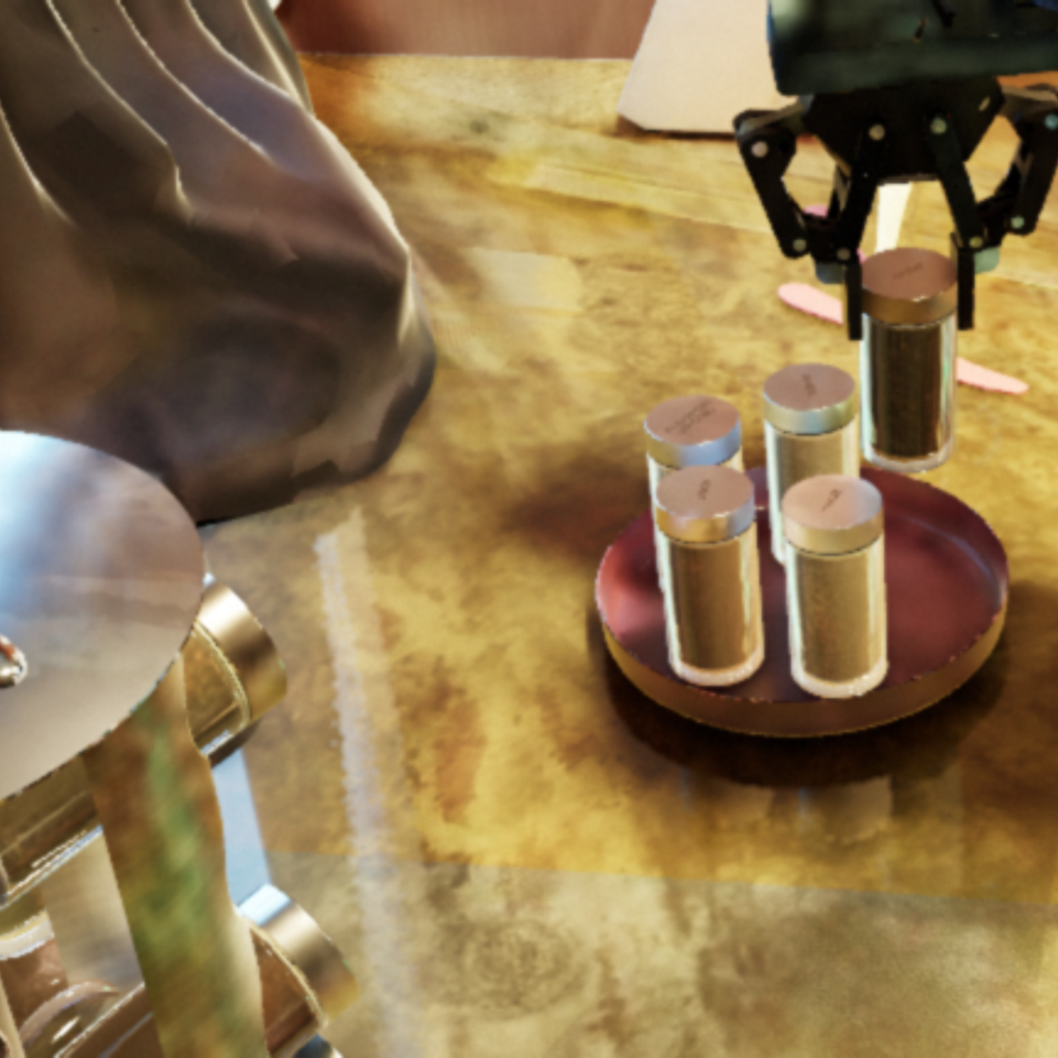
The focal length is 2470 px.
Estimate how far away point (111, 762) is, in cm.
59.6
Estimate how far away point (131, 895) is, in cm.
61.6
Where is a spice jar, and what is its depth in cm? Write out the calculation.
Location: (907, 422)
Edge pixels: (859, 390), (956, 390)
Size in the image = 956 - 859 = 97 px
True size ≈ 4.2 cm
Distance = focal length * true size / size in the image = 2470 * 4.2 / 97 = 106.9 cm
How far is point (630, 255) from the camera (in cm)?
145.6
